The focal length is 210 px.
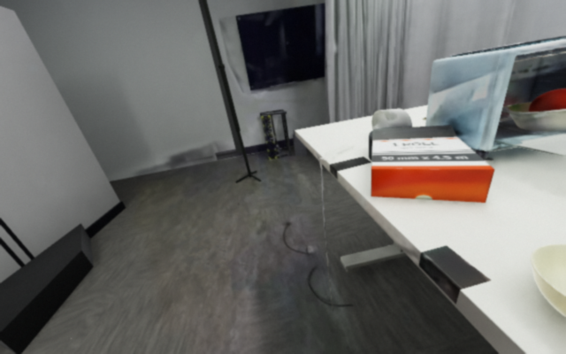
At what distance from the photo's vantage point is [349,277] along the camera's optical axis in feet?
3.591

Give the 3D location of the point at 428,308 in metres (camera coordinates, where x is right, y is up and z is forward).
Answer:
(0.635, -0.573, 0.897)

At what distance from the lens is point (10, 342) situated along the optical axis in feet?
3.192

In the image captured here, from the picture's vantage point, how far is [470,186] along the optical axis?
306mm

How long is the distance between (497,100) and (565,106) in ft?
0.450

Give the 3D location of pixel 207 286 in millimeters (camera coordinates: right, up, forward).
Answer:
(-438, -632, 1189)

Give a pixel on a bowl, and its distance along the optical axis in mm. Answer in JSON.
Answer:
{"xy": [518, 113], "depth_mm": 401}

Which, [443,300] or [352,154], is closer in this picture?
[352,154]

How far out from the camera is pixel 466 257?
9.12 inches

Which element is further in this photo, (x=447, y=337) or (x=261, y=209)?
(x=261, y=209)

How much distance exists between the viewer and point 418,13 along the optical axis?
1.479 m

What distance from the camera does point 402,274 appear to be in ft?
3.477

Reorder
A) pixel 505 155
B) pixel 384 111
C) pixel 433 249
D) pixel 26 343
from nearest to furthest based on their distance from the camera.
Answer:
pixel 433 249 < pixel 505 155 < pixel 384 111 < pixel 26 343

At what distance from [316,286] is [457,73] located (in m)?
1.041

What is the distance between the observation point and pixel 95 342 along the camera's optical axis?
3.257 feet

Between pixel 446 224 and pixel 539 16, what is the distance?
1355mm

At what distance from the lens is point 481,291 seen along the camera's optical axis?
19.6 cm

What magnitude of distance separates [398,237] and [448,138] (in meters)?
0.271
